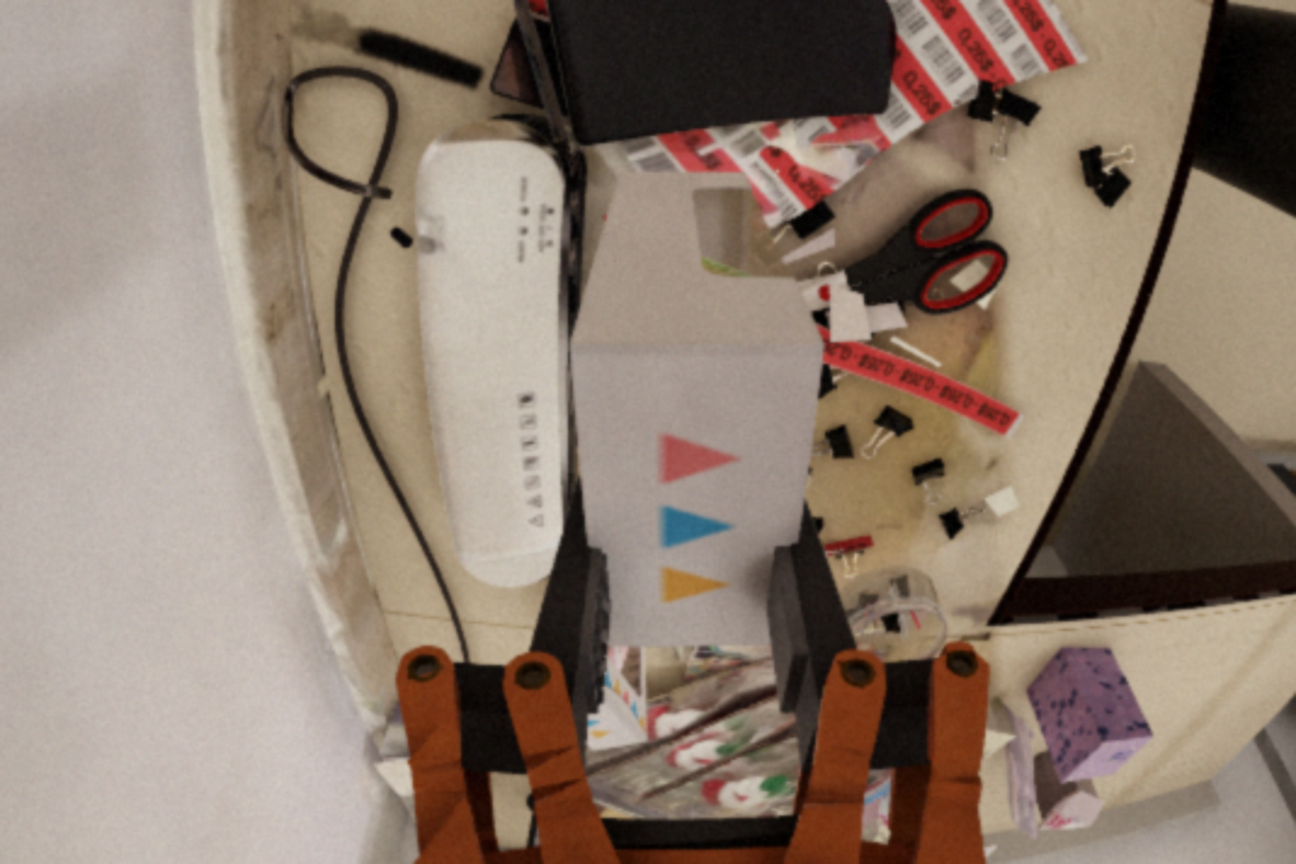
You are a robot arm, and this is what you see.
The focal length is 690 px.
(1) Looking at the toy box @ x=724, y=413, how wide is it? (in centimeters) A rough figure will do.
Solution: Probably around 4 cm.
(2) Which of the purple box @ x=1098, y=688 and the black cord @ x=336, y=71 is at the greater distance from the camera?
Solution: The purple box is deeper.
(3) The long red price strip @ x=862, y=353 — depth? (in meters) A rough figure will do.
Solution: 0.44 m from the camera.
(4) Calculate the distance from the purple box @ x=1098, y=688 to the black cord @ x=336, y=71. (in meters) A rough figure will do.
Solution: It's about 0.86 m.
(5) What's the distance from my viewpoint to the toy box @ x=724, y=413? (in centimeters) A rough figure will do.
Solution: I'd say 12 cm.
